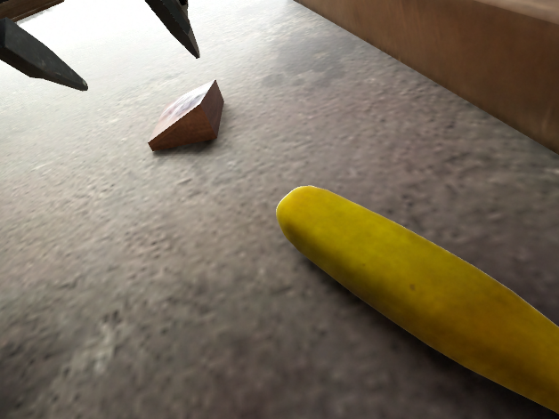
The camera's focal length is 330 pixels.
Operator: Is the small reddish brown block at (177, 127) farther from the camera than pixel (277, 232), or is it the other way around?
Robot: The small reddish brown block at (177, 127).
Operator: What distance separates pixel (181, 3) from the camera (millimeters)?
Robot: Approx. 185 millimeters.
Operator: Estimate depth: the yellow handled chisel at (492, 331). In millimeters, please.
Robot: Approx. 104 millimeters.
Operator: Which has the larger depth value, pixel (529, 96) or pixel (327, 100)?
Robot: Pixel (327, 100).
